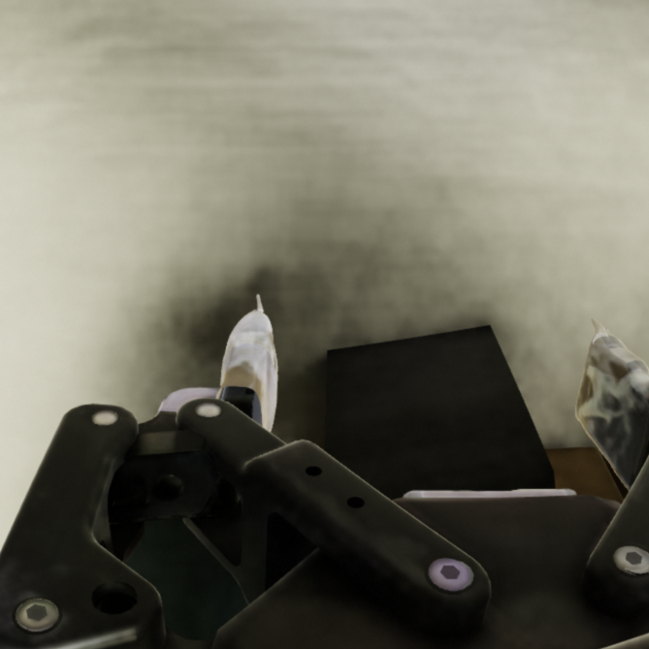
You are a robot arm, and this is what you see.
Determine whether point 176,114 is within 0.2 m of the end-effector fingertips. Return a boolean. Answer: true
Should you shift left or right to be lined up with point 201,279? Reply in plain English. Answer: Left, I think.
In gripper-forward terms, how far away is point 201,279 from the tips? Reply in plain English. Answer: 0.03 m.
